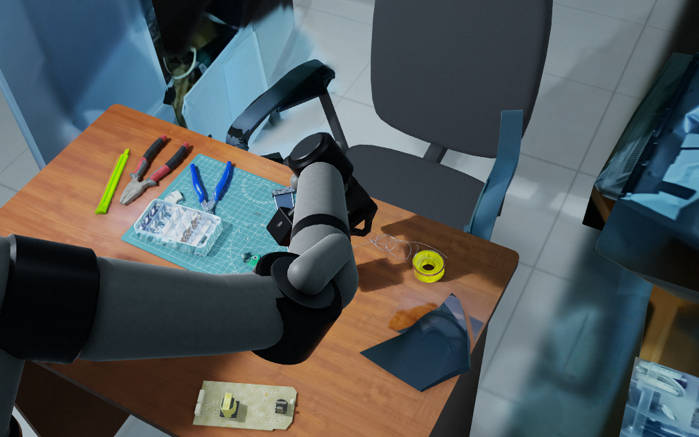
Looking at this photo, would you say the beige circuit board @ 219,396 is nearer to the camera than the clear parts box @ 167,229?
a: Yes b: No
a: Yes
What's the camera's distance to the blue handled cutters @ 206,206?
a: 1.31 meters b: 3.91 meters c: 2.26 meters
a: 1.31 meters
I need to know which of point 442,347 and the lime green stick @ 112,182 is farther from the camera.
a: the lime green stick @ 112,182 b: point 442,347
a: the lime green stick @ 112,182
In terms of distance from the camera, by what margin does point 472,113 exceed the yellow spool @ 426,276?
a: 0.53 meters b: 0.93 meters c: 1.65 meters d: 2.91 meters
a: 0.53 meters
